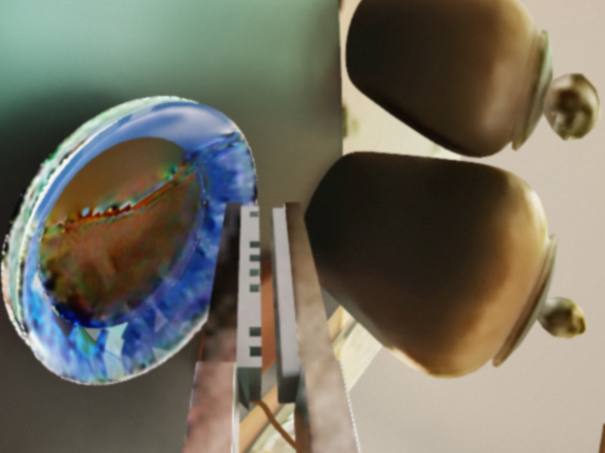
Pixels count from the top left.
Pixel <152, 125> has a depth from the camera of 0.101 m.
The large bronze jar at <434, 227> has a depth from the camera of 0.203 m.
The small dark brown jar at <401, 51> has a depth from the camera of 0.187 m.
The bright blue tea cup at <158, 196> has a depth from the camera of 0.119 m.
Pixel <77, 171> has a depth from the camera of 0.091 m.
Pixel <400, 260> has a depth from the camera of 0.208 m.
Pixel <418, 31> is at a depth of 0.180 m.
